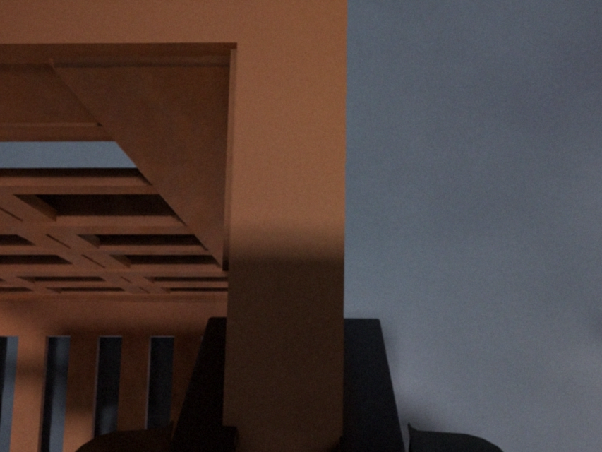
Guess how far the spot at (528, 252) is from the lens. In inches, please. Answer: 15.8 inches, roughly.
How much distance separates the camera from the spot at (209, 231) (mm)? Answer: It's about 205 millimetres away.
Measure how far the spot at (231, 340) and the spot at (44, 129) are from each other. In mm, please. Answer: They're about 59 millimetres apart.
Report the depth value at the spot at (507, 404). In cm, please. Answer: I'd say 38.6 centimetres.
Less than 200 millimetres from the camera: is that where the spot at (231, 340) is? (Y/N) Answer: Y
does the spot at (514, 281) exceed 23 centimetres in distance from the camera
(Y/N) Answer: Y
